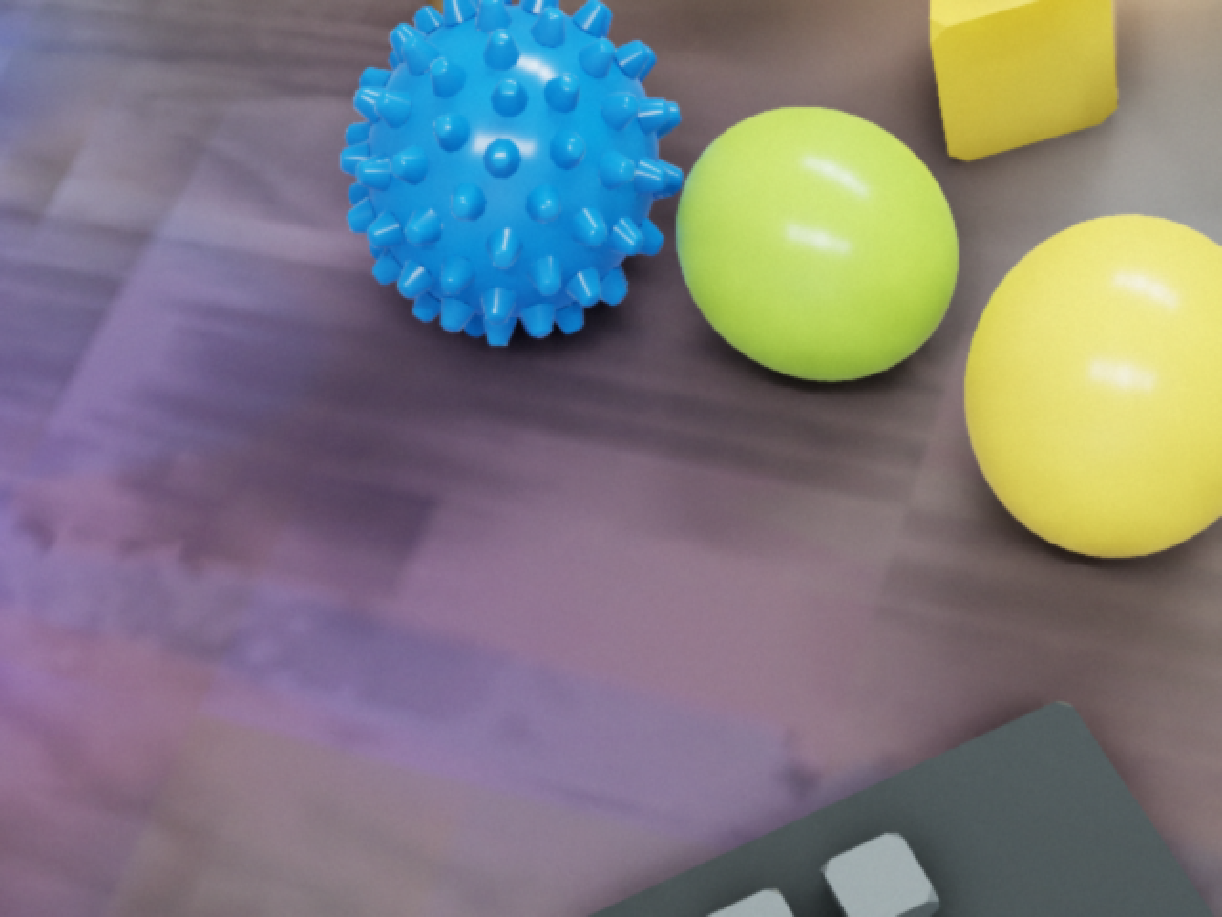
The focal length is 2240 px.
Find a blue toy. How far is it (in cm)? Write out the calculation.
Position in the image: (482, 104)
Endpoints: (346, 172), (683, 172)
Size in pixels = 683 − 346 = 337 px
Real size ≈ 5.6 cm
Depth = focal length × real size / size in pixels = 2240 × 5.6 / 337 = 37.2 cm
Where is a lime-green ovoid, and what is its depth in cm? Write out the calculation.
Position in the image: (829, 262)
Endpoints: (675, 243), (958, 243)
Size in pixels = 958 − 675 = 283 px
Real size ≈ 4.5 cm
Depth = focal length × real size / size in pixels = 2240 × 4.5 / 283 = 35.6 cm
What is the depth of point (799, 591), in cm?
35.6
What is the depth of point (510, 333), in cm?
37.6
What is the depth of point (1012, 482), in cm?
32.5
